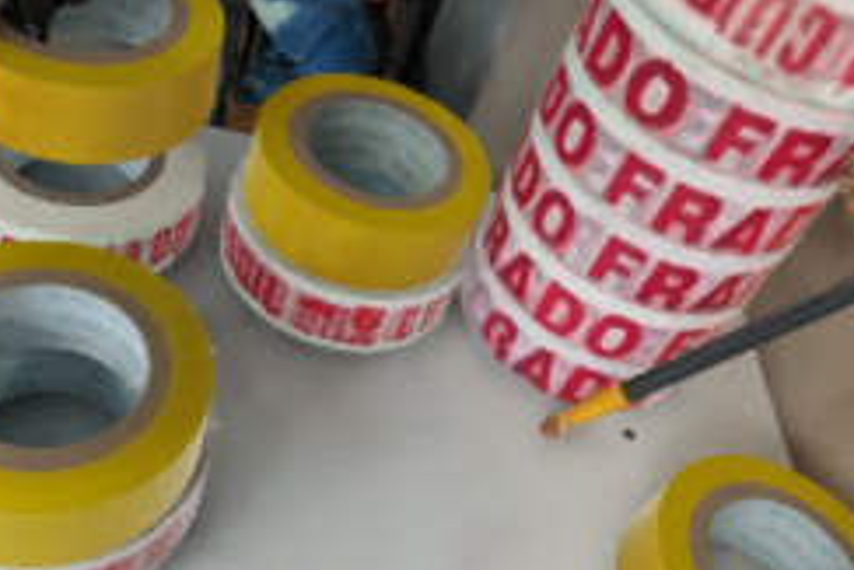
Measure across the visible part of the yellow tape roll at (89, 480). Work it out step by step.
True size ~ 13.4 cm
Edge pixels: (33, 241), (33, 569)
Size in pixels = 569 - 241 = 328 px
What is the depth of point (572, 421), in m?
0.480
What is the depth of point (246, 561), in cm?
40.7
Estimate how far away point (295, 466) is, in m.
0.446
